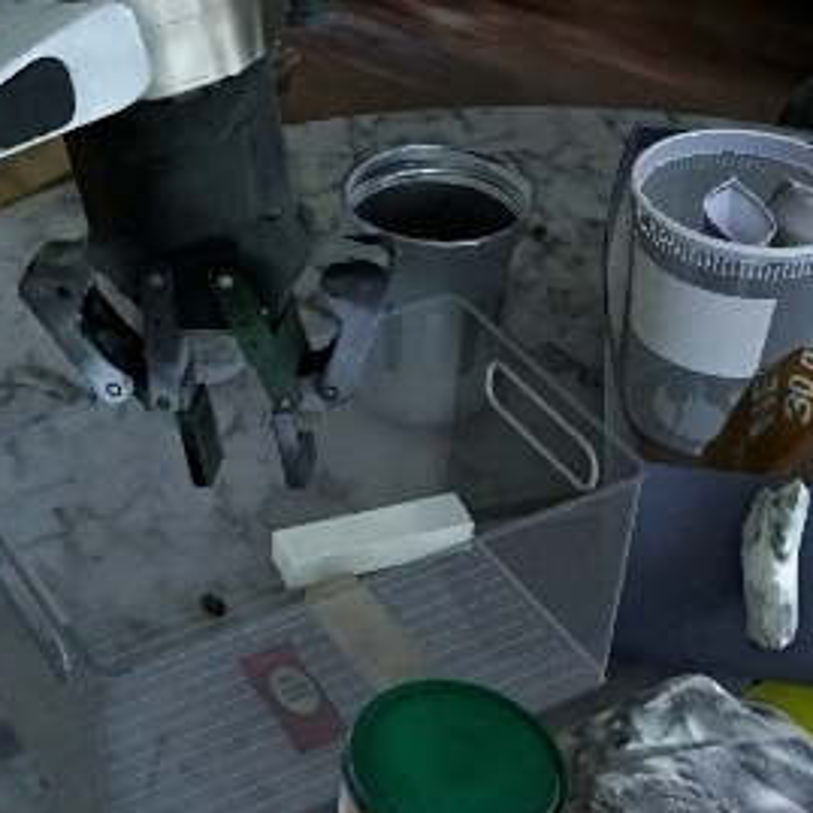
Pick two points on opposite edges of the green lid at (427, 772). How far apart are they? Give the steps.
Real span ≈ 8.6 cm
Opposite edges: (351, 772), (568, 772)
Span in pixels = 568 - 351 = 217 px
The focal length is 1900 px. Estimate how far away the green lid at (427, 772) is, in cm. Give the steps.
Distance = focal length * real span / span in pixels = 1900 * 8.6 / 217 = 75.3 cm
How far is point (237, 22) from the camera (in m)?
0.578
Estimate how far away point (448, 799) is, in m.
0.719
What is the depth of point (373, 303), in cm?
64.3
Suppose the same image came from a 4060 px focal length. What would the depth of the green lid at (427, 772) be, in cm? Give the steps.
Distance = focal length * real span / span in pixels = 4060 * 8.6 / 217 = 160.9 cm
